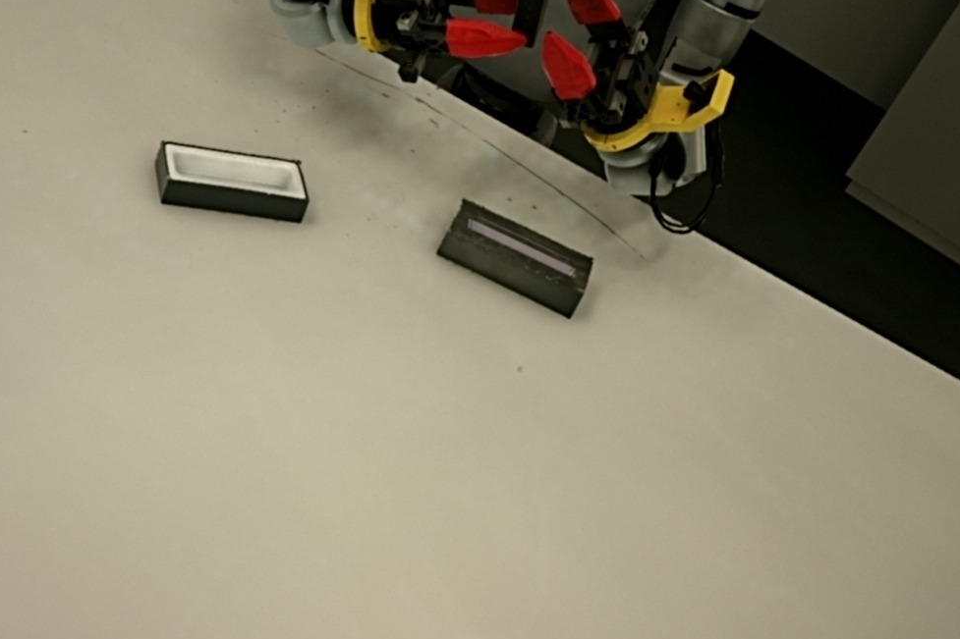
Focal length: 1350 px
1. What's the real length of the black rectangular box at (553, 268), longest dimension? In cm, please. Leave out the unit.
11.2
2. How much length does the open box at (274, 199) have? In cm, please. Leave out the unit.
11.1
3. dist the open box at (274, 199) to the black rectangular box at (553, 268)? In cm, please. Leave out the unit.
21.7
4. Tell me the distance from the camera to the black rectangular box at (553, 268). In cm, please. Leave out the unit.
101.3
